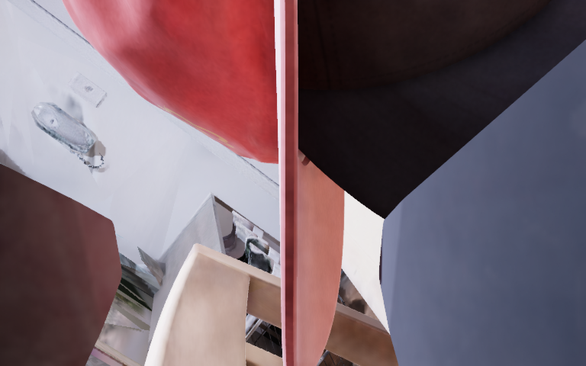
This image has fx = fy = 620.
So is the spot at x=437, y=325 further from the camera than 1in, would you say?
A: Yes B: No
A
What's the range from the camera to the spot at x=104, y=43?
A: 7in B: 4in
A
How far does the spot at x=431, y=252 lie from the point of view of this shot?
3in
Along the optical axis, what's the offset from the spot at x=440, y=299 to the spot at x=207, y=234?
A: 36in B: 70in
B
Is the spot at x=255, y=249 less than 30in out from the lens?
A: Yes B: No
B
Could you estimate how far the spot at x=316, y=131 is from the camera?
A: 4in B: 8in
B
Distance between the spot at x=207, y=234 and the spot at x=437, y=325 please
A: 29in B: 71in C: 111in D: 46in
B
